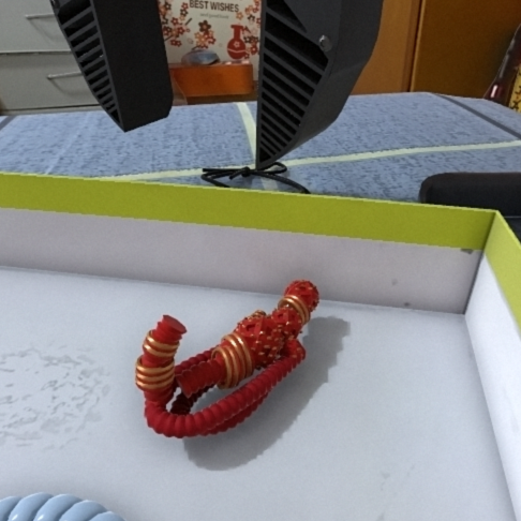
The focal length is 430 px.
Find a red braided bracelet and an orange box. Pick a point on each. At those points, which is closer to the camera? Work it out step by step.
Red braided bracelet: pixel (155, 367), depth ~ 8.6 cm
Orange box: pixel (237, 74), depth ~ 147.5 cm
Compare the depths: 8.6 < 147.5
Closer: red braided bracelet
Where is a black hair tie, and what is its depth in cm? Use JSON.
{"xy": [244, 170], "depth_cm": 21.0}
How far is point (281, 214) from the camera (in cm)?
12.6
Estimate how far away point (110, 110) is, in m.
0.16
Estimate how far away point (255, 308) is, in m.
0.13
